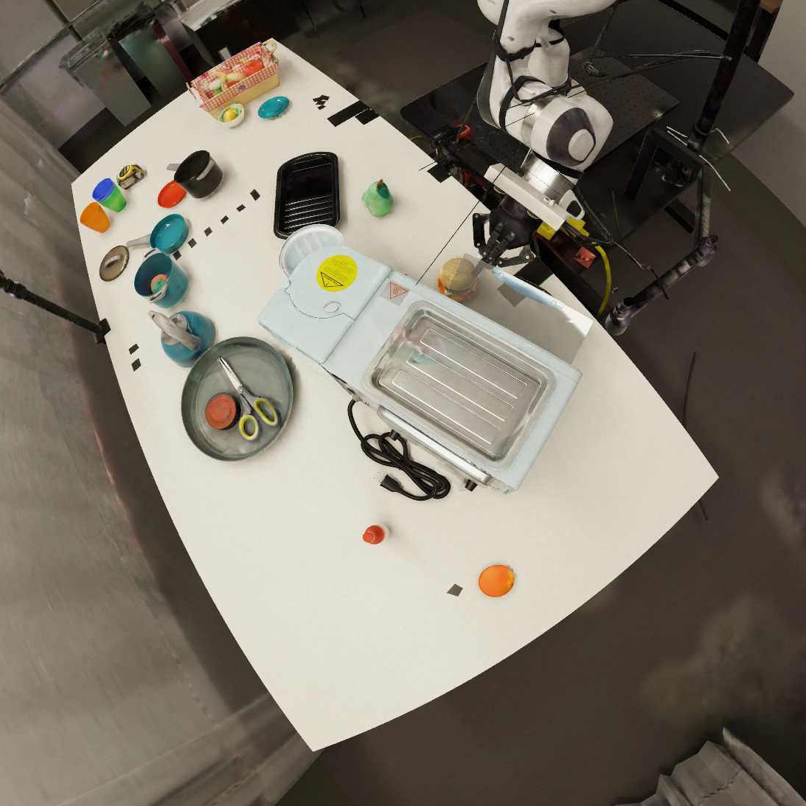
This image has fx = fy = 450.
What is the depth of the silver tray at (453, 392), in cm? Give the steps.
Actual size ~ 22.8 cm
Edge pixels: (388, 337), (533, 427)
Size in pixels = sqrt((533 - 388)**2 + (427 - 337)**2) = 171 px
Distance from the camera = focal length * actual size / size in pixels = 450 * 22.8 / 171 = 60.0 cm
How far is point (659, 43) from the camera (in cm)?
95.8
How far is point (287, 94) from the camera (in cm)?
116.4
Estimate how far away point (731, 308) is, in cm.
139.2
